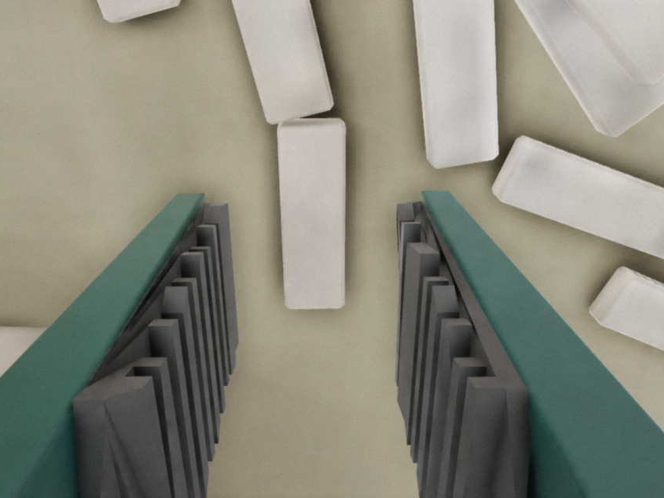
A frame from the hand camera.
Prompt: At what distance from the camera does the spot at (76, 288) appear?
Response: about 3.9 inches

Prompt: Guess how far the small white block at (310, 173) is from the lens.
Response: about 3.4 inches

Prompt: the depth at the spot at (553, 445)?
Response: about 1.3 inches

